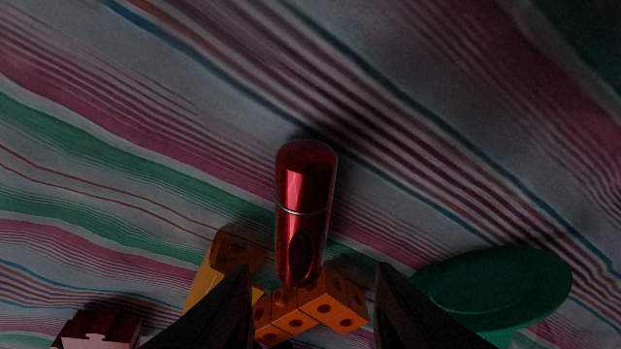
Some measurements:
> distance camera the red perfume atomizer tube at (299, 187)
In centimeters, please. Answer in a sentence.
The red perfume atomizer tube at (299, 187) sits 10 centimeters from the camera.
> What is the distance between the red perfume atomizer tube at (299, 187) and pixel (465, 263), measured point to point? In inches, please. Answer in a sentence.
The straight-line distance between the red perfume atomizer tube at (299, 187) and pixel (465, 263) is 4 inches.
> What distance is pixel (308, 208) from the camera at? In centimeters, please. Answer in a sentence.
The range from the camera to pixel (308, 208) is 11 centimeters.
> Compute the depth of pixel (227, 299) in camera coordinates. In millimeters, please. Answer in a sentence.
Pixel (227, 299) sits 72 millimeters from the camera.
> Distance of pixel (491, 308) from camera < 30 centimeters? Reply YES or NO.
YES
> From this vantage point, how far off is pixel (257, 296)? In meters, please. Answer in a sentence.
From the viewpoint of this photo, pixel (257, 296) is 0.14 meters away.
